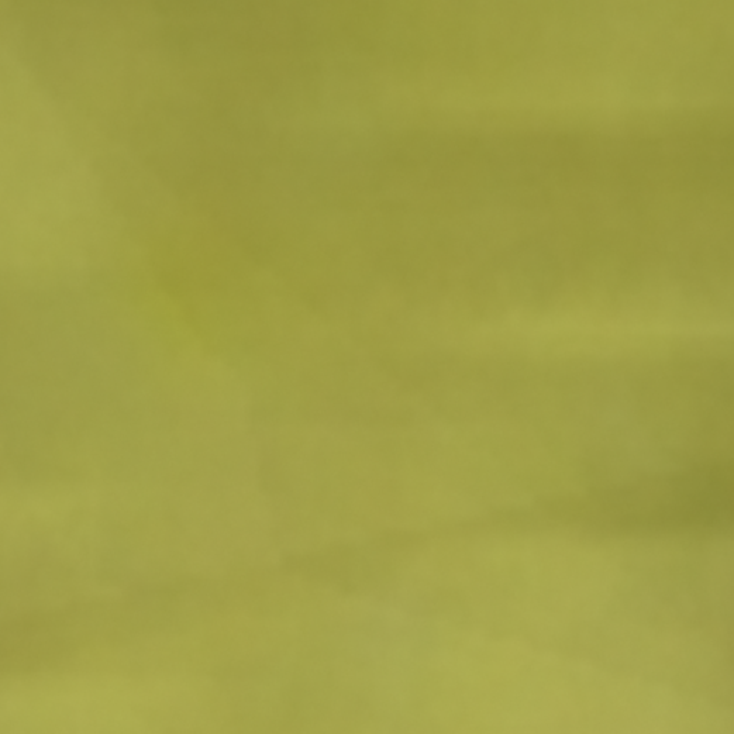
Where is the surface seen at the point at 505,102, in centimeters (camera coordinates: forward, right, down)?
(5.6, 0.8, -1.4)

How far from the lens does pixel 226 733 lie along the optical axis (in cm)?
6.5

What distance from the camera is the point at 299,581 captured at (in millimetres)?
63

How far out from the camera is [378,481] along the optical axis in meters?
0.061

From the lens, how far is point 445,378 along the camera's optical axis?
6.0 centimetres

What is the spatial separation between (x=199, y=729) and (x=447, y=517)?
0.021m

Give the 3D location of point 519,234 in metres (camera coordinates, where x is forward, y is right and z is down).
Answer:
(0.057, 0.009, -0.007)

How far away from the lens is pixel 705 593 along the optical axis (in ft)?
0.204

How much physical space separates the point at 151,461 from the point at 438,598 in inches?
0.76

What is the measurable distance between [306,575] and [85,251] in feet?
0.076

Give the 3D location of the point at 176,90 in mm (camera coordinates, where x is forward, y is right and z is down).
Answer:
(56, -10, -15)

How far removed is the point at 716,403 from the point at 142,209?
0.035 m

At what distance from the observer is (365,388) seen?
0.060 meters

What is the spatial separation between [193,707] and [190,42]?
0.040 m

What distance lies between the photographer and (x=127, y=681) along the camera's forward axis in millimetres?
65

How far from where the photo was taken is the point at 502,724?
65mm

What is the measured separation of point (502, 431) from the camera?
0.197 feet
